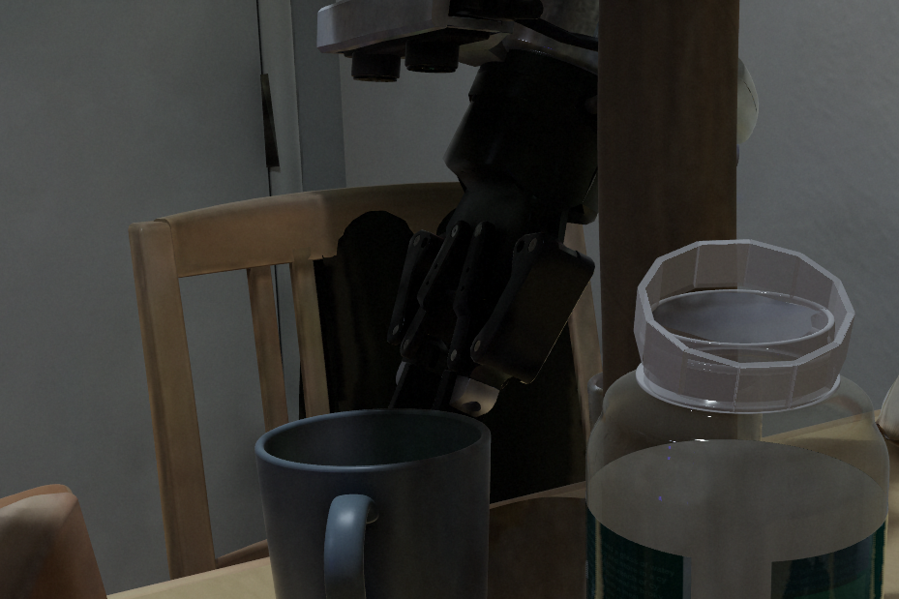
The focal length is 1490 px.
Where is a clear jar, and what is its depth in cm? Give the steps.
Pixel: (708, 429)
Edges: (592, 429), (878, 429)
Size in pixels = 878 - 592 = 286 px
True size ~ 7.2 cm
Distance from the camera = focal length * true size / size in pixels = 1490 * 7.2 / 286 = 37.5 cm
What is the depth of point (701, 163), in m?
0.464
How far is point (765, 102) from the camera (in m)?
1.495
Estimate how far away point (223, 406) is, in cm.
217.0
